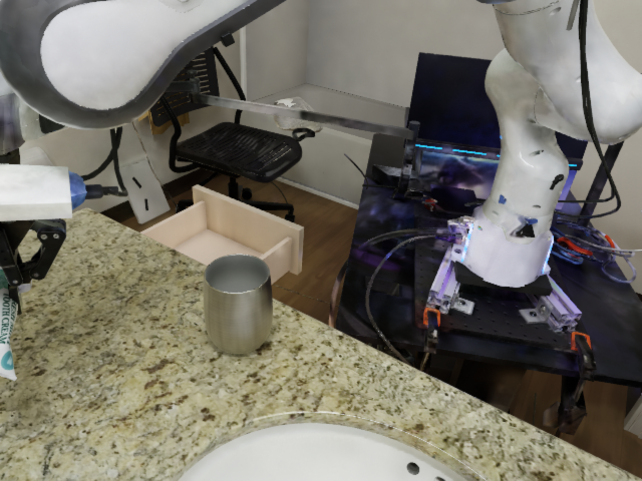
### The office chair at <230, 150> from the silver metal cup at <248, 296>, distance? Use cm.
Approx. 164cm.

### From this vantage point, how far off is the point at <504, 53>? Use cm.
Approx. 74cm.

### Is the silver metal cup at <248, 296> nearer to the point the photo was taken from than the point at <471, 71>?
Yes.

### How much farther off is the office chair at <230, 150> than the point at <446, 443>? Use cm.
Approx. 157cm.

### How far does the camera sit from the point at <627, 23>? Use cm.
Approx. 162cm.

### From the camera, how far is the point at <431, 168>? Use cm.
Approx. 124cm.

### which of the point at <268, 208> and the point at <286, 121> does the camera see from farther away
The point at <268, 208>.

